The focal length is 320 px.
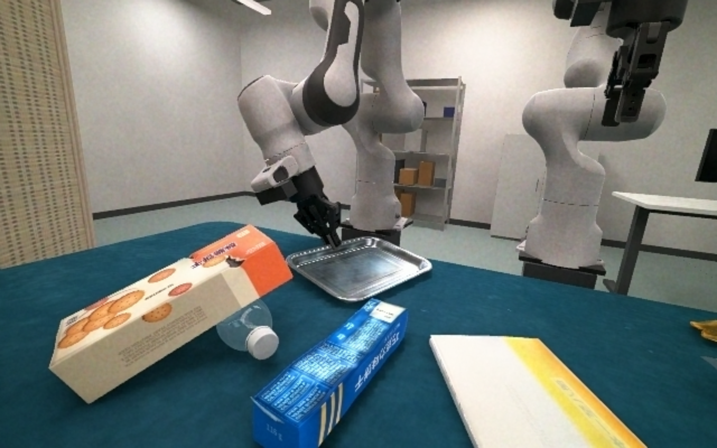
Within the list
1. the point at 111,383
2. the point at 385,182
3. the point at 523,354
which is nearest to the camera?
the point at 111,383

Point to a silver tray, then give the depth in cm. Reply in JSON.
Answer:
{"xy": [365, 259], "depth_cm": 67.6}

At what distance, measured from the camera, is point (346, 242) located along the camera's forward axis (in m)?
0.705

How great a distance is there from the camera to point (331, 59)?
1.767 feet

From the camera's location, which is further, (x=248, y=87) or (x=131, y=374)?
(x=248, y=87)

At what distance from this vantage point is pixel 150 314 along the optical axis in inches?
12.16

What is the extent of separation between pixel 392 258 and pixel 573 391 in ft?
1.339

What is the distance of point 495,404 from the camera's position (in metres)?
0.308

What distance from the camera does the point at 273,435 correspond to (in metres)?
0.253

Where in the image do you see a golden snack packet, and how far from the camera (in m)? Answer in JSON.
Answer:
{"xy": [709, 327], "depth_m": 0.473}

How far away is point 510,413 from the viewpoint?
299mm

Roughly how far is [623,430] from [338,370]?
0.261 metres

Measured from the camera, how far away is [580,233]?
28.10 inches

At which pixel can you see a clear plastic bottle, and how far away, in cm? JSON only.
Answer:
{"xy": [249, 315], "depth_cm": 36.1}

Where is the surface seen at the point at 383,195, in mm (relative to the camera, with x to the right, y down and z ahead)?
(73, -83, 934)

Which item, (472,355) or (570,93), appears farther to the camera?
(570,93)

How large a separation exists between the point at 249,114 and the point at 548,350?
57.3cm

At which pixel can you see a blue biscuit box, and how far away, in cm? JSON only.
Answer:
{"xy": [283, 410], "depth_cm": 24.8}

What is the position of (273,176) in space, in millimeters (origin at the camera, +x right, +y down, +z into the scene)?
(-146, -82, 557)

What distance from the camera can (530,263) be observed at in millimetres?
754

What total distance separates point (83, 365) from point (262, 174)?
0.372m
